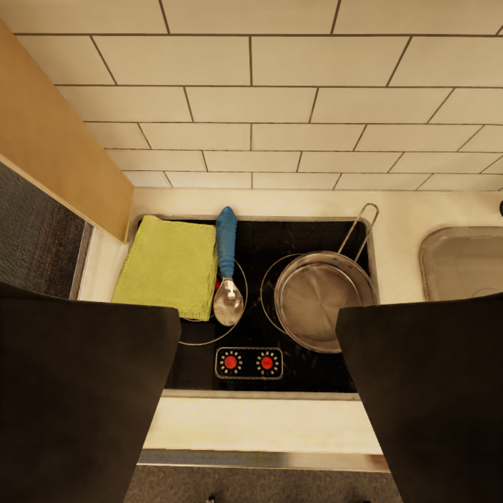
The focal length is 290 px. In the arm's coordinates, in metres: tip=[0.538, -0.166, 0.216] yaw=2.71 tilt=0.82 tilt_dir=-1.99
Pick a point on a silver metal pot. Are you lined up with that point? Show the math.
Silver metal pot: pixel (317, 292)
Going straight down, the gripper lands at: (256, 332)
Error right in the picture: about 0.065 m
Error up in the picture: about 0.041 m
Picture right, in the arm's axes = (cos(yaw), sin(yaw)) = (cos(2.71), sin(2.71)) = (-0.908, 0.418)
Picture up, in the arm's axes = (-sin(yaw), cos(yaw)) = (-0.418, -0.908)
Move = error right * picture right + error up * picture up = 0.065 * (-0.908, 0.418) + 0.041 * (-0.418, -0.908) = (-0.076, -0.010) m
Target = tip + move = (0.538, -0.166) + (-0.076, -0.010) = (0.462, -0.176) m
Distance to move = sqrt((-0.076)^2 + (-0.010)^2) = 0.077 m
Lined up (within 0.02 m)? 0.077 >= 0.02, so no
